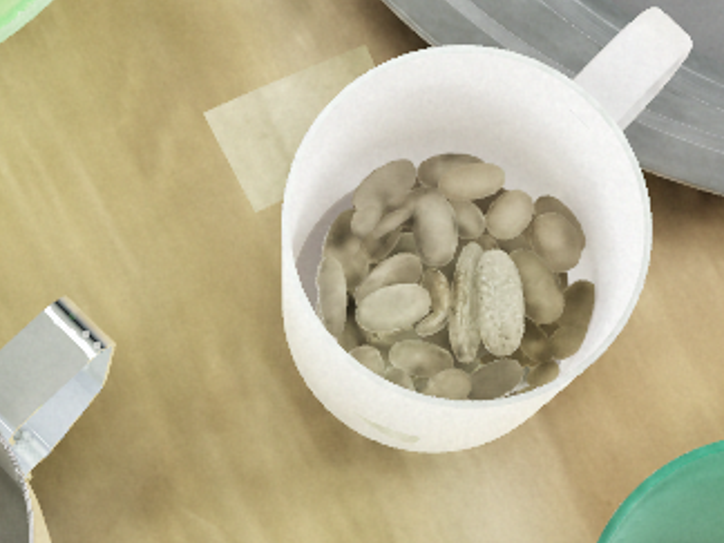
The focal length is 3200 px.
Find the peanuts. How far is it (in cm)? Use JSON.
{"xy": [356, 264], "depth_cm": 67.3}
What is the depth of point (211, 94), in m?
0.709
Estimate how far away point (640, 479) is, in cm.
70.9
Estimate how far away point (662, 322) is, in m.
0.714
